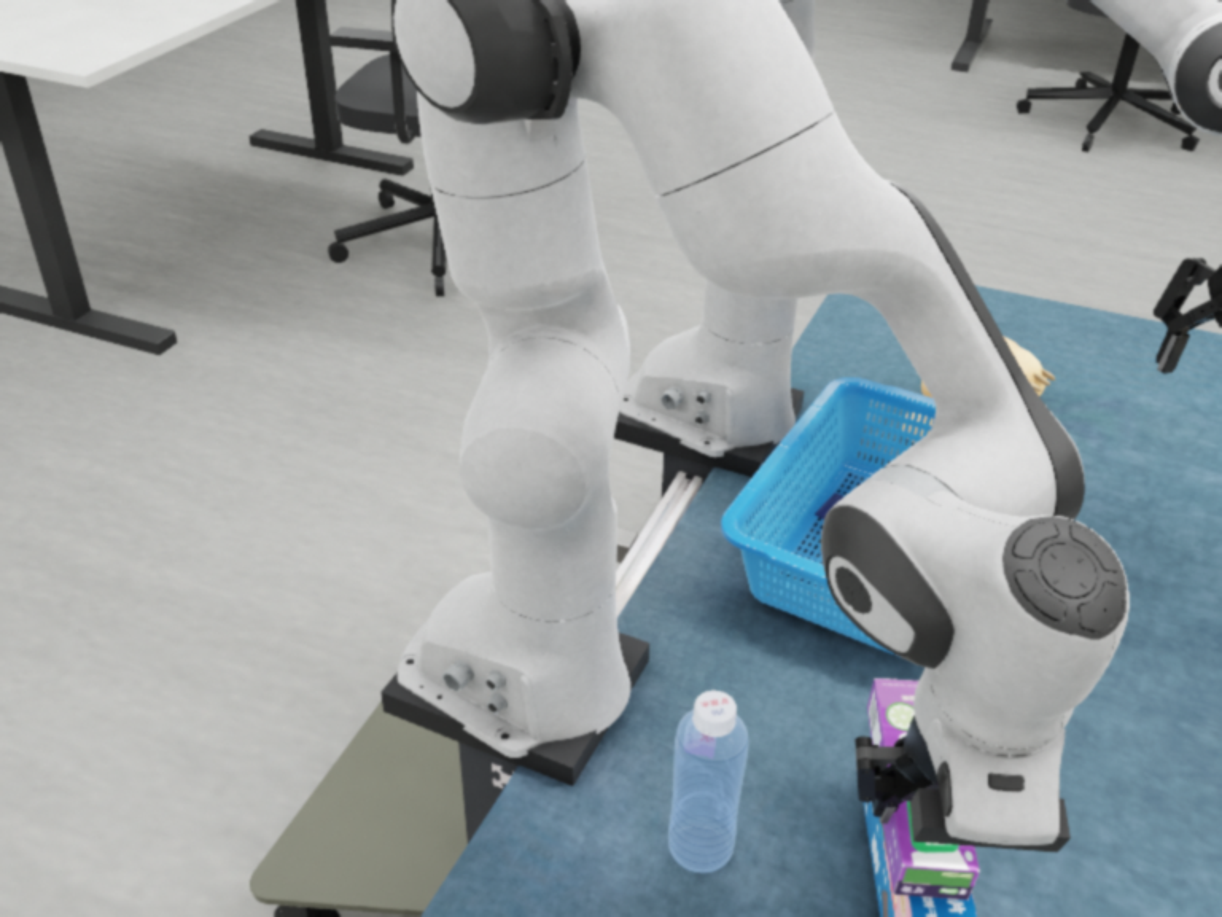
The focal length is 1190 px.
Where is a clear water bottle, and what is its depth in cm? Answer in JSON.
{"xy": [707, 803], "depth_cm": 94.1}
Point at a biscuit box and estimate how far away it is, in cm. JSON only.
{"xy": [879, 847], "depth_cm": 99.0}
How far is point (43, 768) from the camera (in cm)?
198.4
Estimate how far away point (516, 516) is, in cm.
85.3
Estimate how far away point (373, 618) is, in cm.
227.7
